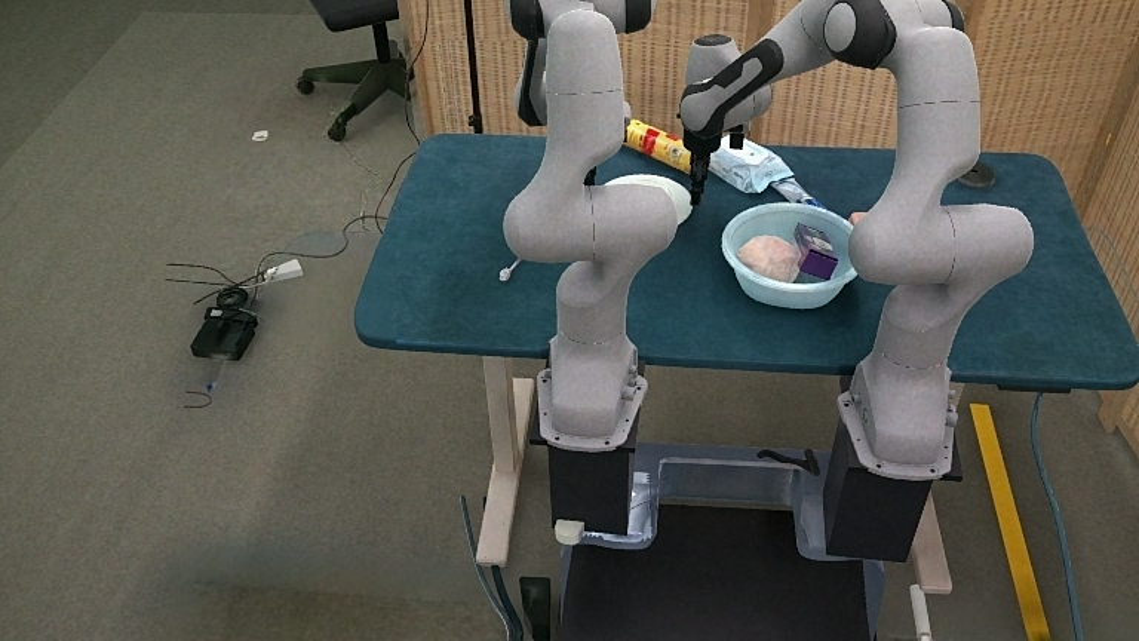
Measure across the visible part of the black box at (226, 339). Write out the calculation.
Real span ~ 15.8 cm
Edges: (194, 336), (250, 342)
Apparent span = sqrt((250 - 194)**2 + (342 - 336)**2) = 56 px
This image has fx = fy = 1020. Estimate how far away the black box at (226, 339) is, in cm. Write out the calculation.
Distance = focal length * real span / apparent span = 1020 * 15.8 / 56 = 287.8 cm
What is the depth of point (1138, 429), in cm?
249.0
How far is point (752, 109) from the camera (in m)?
1.824
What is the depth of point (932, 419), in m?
1.548
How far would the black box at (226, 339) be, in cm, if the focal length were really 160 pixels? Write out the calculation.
Distance = focal length * real span / apparent span = 160 * 15.8 / 56 = 45.1 cm
